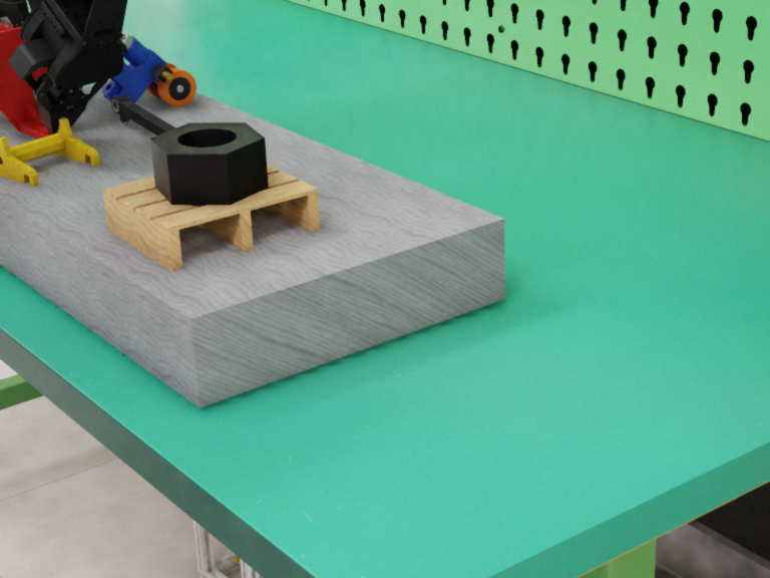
Question: Judging by the image, how wide do you think the black hexagonal nut at x=183, y=166 is (feet)?
Answer: 0.3 feet

Question: Please report the distance between the lens and the rocker at x=60, y=140. Use feet.
Answer: 4.8 feet

Question: Distance of the handle at x=153, y=123 from the lens (feet)?
Answer: 4.9 feet

Question: What's the 3D distance the pallet at x=135, y=213 to the rocker at x=60, y=140 (feet)?
Answer: 0.9 feet

